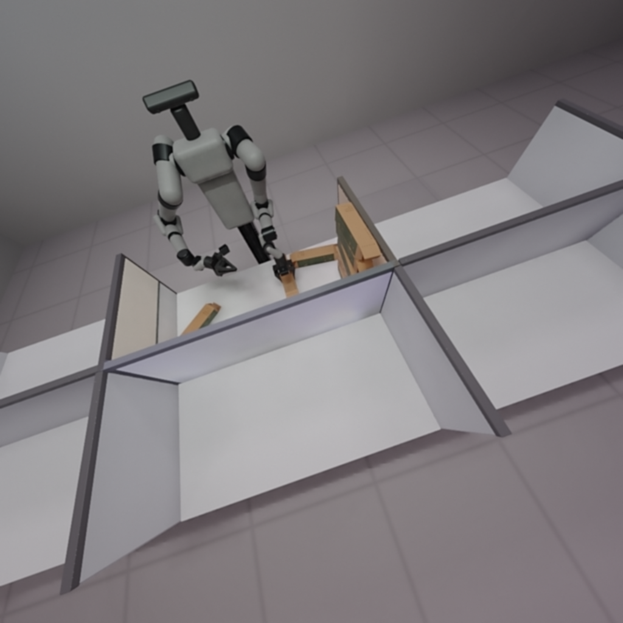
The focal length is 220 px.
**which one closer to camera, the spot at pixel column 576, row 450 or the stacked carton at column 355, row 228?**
the stacked carton at column 355, row 228

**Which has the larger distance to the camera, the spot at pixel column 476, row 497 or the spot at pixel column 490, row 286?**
the spot at pixel column 476, row 497

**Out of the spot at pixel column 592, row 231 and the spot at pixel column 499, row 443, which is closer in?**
the spot at pixel column 592, row 231

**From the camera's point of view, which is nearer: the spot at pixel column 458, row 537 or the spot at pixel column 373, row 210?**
the spot at pixel column 458, row 537

